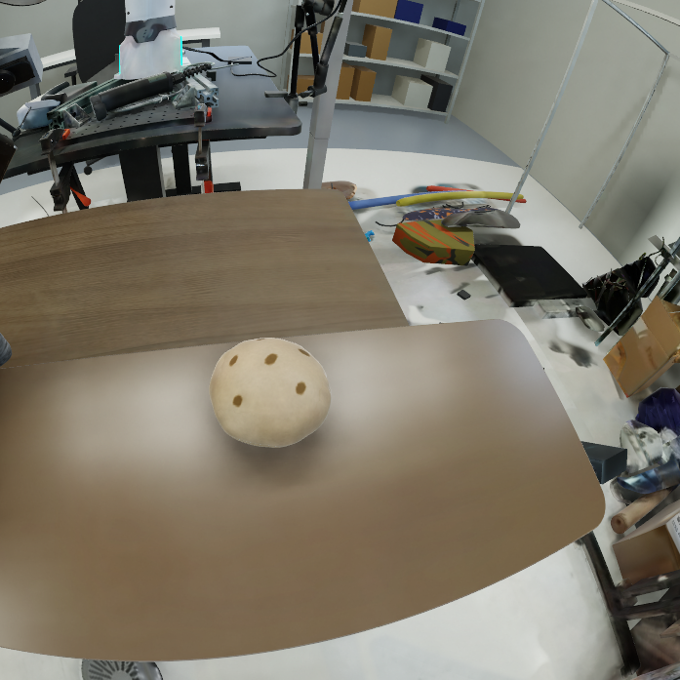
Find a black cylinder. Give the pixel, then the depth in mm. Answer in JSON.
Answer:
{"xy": [156, 88], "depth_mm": 551}

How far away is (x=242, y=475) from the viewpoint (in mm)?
150

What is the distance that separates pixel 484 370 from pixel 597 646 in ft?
4.115

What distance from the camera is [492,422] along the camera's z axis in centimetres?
18.6

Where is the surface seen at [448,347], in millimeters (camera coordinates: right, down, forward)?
(63, 4, 214)

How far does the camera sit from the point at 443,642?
2.350ft

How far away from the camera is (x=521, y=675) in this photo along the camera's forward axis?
646mm

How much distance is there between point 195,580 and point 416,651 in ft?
3.044

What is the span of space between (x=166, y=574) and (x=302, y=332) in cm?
27.5

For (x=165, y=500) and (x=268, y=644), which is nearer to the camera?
(x=268, y=644)

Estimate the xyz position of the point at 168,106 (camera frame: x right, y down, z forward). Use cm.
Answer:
(-32.6, -44.6, 57.0)

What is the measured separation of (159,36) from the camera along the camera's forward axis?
547 millimetres

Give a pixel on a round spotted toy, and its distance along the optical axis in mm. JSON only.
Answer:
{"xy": [249, 394], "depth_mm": 136}

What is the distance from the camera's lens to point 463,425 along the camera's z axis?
182 mm

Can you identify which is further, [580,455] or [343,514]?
[580,455]

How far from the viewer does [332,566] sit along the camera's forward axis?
0.433 feet

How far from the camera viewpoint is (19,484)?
0.397 ft

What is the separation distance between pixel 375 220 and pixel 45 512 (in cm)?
184.9

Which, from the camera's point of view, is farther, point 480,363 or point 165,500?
point 480,363
